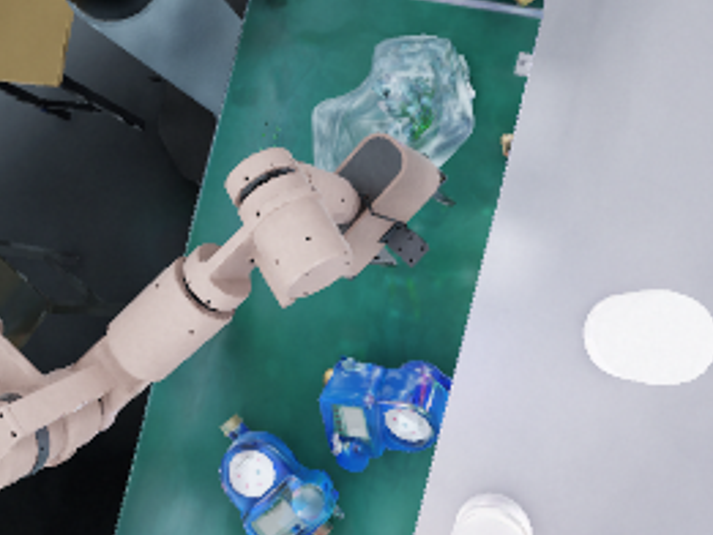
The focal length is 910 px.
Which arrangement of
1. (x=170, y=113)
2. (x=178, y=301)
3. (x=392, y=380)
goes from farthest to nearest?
(x=170, y=113) > (x=392, y=380) > (x=178, y=301)

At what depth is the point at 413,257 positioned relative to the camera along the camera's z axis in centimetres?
90.2

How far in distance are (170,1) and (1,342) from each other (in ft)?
2.35

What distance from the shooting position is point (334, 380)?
1161 mm

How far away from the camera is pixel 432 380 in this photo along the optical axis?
45.65 inches

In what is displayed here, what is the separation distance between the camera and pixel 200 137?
6.804 feet

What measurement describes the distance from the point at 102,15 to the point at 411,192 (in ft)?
2.15

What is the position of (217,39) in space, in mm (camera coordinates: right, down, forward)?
(-236, -386, 1519)

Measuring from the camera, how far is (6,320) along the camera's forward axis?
5.512 ft

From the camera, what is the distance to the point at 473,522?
2.120ft

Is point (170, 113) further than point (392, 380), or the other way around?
point (170, 113)

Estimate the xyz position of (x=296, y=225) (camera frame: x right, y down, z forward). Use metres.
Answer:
(-0.044, -0.031, 0.662)

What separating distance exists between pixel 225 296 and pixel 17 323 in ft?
3.64

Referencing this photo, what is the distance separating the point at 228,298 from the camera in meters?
0.71

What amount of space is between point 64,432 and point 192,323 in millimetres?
147

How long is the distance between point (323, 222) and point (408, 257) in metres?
0.24

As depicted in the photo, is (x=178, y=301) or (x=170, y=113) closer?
(x=178, y=301)

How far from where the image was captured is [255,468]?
3.840 feet

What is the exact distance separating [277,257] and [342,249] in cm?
4.8

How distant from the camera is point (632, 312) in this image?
543 mm

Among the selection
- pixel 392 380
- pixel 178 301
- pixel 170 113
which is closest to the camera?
pixel 178 301

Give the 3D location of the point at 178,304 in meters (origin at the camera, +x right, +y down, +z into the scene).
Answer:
(-0.140, 0.029, 0.712)

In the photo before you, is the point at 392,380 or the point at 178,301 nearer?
the point at 178,301
